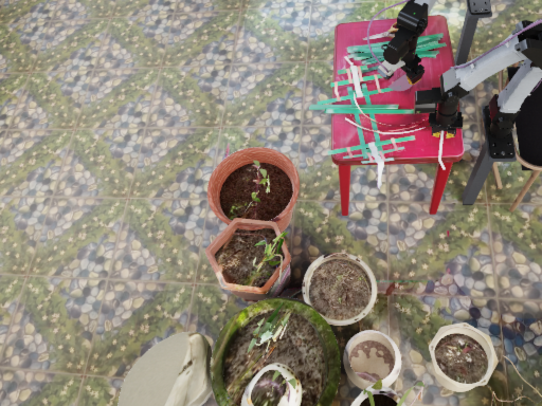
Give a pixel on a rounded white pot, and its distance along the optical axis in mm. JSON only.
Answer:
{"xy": [360, 356], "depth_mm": 1802}

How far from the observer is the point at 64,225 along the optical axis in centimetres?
228.0

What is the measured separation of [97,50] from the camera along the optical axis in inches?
109.17

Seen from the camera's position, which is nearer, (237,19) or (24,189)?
(24,189)

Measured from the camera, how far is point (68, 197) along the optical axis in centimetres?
234.9

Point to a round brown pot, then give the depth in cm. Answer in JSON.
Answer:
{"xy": [271, 173], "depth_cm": 199.0}

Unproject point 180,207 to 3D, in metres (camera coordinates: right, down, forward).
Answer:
(-0.417, 0.022, 2.220)

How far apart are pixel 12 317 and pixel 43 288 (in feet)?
0.580

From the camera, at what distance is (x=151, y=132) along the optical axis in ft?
8.011

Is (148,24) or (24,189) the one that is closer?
(24,189)

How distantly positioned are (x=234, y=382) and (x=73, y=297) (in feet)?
2.981

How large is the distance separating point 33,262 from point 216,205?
0.972m

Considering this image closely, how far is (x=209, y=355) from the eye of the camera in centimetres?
168.8

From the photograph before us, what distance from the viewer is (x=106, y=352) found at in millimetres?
1974

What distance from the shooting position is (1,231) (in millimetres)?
2325

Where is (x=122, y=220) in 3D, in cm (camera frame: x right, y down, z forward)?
(-69.2, 8.1, 224.1)

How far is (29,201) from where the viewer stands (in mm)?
2376

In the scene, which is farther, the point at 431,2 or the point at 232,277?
the point at 232,277

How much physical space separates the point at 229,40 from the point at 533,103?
1.557 metres
